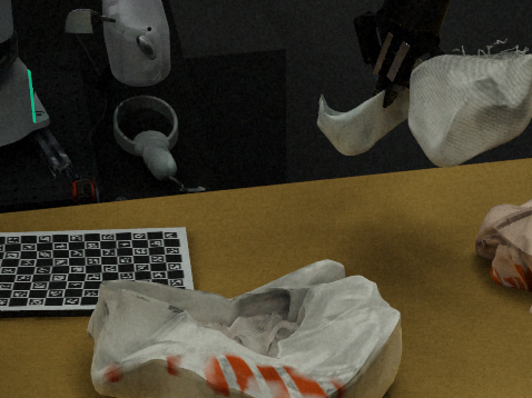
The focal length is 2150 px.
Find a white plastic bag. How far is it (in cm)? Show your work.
Position in the image: (222, 352)
Opposite edges: (91, 371), (401, 341)
Span in pixels = √((401 − 91)² + (371 − 341)²) = 311 px
Real span ≈ 33.4 cm
Depth = focal length × real span ÷ span in pixels = 2150 × 33.4 ÷ 311 = 230.9 cm
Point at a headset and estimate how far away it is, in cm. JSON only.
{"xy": [139, 43], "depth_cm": 286.5}
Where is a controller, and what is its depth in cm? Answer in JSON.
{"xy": [160, 165], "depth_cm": 290.8}
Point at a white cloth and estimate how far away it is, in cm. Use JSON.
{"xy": [485, 116], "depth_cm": 244.1}
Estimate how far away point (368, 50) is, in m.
2.58
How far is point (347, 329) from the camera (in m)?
2.33
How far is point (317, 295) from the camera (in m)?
2.45
